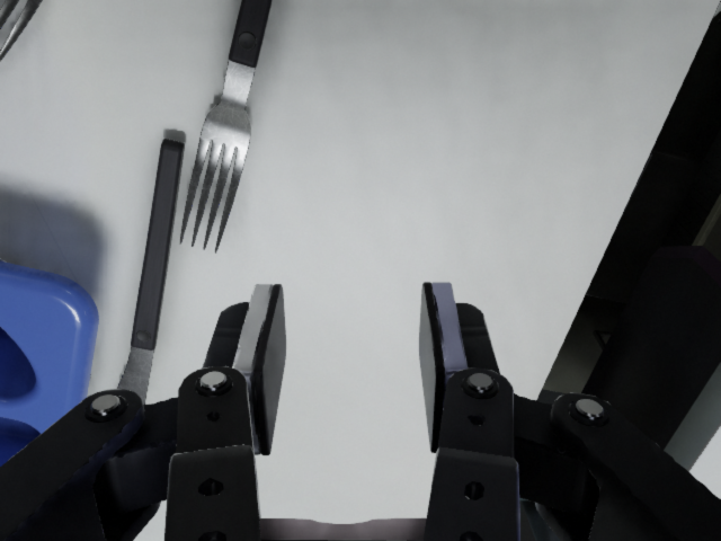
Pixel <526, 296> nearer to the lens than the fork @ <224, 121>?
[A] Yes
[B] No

B

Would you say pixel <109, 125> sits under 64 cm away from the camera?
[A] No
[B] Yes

B

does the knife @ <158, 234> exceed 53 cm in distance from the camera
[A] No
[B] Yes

A

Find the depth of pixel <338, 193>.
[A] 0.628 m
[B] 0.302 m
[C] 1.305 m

B

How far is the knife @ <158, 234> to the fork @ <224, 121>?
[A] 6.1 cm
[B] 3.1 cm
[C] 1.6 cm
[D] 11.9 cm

A

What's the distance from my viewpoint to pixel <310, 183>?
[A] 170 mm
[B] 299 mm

B

